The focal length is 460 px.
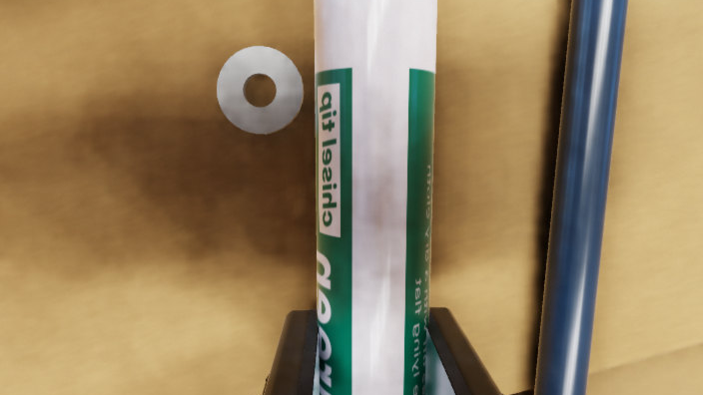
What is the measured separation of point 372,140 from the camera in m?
0.064

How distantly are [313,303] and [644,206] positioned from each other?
0.075 m

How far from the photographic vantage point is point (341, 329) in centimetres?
6.9

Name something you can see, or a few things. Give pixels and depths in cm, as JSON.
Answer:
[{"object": "washer", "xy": [255, 65], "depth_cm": 9.6}]

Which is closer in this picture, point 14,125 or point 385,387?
point 385,387

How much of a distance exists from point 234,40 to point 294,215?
3.9cm

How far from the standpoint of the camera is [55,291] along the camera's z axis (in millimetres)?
103

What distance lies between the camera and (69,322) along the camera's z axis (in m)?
0.104

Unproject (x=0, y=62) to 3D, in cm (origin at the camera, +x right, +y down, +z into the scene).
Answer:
(-7.5, -2.9, 9.9)

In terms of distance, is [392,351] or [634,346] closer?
[392,351]

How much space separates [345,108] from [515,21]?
0.054m

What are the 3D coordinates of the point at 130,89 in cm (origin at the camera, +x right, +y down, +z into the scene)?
(-4.7, -2.3, 9.9)

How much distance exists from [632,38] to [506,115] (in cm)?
3.0

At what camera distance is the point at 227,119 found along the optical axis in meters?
0.099

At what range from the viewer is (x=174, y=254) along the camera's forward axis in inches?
4.02

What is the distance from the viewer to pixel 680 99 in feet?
0.322

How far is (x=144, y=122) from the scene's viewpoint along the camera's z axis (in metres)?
0.100
